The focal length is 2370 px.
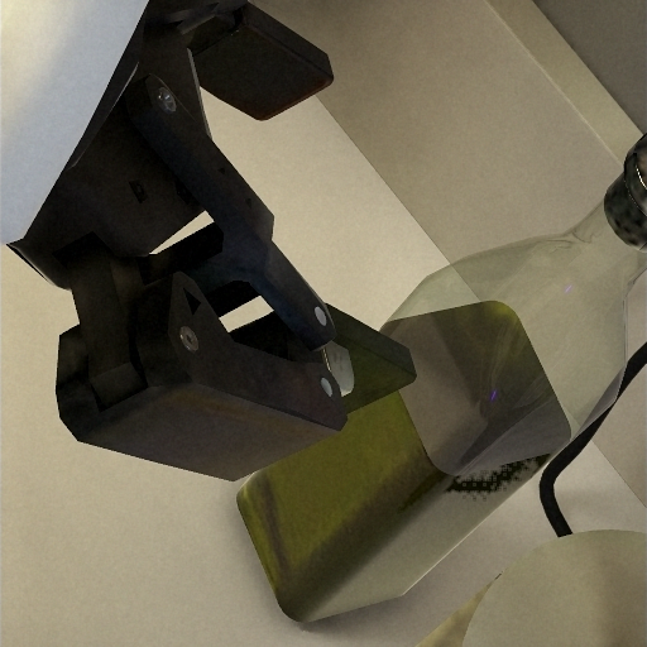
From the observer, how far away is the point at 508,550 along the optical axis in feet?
2.970

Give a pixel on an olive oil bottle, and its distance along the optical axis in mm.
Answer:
(541, 358), 712 mm

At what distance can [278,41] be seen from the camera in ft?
1.693

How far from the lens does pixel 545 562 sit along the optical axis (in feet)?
1.762

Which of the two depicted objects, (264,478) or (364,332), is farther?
(264,478)

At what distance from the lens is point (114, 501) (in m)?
0.846

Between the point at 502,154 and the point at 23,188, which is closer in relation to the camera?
the point at 23,188

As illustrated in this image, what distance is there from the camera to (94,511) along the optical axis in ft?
2.757

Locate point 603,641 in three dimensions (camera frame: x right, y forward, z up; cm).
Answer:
(6.3, 53.3, -7.1)

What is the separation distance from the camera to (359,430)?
782 millimetres

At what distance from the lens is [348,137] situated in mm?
974

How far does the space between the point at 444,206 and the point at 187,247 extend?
496mm

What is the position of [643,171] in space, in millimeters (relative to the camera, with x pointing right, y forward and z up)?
(89, 662, 43)

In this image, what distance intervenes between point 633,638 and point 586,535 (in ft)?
0.086

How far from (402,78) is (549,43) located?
72 millimetres

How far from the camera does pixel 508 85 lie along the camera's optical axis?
89.6cm

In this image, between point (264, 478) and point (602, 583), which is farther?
point (264, 478)

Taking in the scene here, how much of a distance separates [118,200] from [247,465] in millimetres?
66
